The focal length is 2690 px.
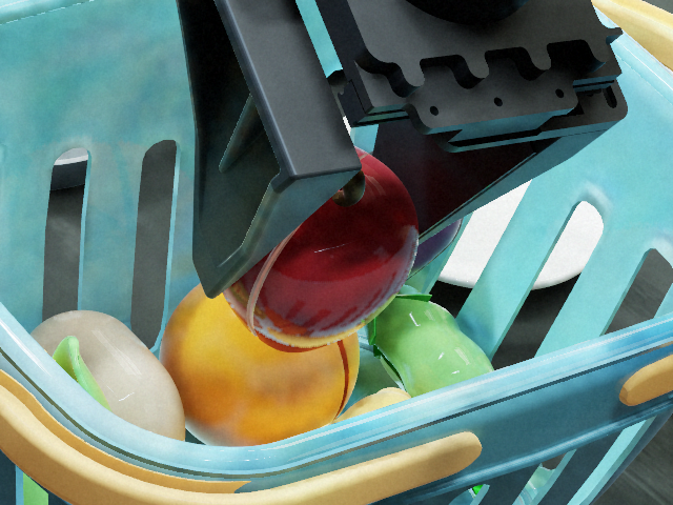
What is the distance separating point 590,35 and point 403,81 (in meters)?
0.062

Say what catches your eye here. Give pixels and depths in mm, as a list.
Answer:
- red apple (306, 294): 673 mm

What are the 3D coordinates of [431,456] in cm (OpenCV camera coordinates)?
(2.2, 4.8, 63.5)

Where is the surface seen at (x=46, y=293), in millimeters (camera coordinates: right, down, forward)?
(-90, 13, 835)

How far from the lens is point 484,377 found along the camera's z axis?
0.647 meters

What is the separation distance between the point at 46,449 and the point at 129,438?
0.019 metres

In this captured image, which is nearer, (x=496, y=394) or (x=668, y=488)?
(x=496, y=394)

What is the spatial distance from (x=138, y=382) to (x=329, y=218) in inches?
4.04

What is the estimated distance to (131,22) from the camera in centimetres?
74.7

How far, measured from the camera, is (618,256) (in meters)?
0.789

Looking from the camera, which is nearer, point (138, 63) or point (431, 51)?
point (431, 51)

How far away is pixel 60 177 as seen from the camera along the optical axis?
86.9cm

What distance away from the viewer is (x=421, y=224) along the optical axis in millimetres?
703

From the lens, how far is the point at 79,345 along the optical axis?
2.472 ft

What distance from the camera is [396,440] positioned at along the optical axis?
2.066 feet

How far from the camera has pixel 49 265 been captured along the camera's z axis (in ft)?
2.774

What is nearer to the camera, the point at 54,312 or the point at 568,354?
the point at 568,354

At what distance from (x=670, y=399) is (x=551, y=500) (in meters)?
0.062
